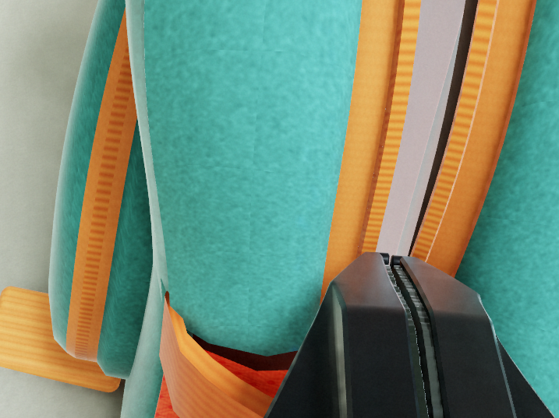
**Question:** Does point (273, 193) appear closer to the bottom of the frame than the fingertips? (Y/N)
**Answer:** N

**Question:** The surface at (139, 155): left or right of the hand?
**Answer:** left

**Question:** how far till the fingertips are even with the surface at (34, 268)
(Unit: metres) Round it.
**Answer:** 0.09 metres

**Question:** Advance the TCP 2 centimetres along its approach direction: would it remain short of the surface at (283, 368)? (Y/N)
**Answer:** N

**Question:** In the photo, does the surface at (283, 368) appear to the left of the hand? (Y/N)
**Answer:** Y

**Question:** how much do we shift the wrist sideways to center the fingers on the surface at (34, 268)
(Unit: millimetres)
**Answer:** left: 90 millimetres

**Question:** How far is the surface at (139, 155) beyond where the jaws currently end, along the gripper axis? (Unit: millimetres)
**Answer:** 41 millimetres

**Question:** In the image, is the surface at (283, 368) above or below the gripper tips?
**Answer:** below

